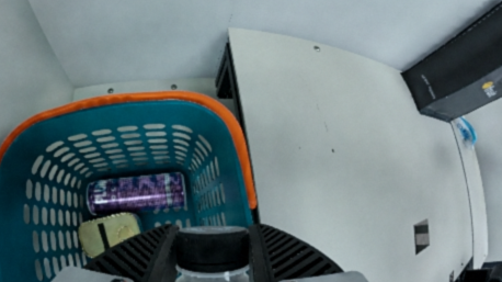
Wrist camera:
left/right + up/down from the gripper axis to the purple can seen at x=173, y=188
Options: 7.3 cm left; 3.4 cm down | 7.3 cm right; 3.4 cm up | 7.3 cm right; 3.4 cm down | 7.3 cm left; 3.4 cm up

7.3 cm left; 3.4 cm down

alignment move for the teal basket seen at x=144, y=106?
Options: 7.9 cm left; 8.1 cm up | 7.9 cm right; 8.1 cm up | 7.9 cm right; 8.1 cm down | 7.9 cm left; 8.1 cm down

7.9 cm left; 8.1 cm up

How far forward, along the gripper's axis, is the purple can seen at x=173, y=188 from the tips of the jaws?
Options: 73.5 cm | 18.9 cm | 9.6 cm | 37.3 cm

18.9 cm

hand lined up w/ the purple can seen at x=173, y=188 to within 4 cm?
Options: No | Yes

No

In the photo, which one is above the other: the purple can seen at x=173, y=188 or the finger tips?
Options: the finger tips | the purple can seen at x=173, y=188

the purple can seen at x=173, y=188

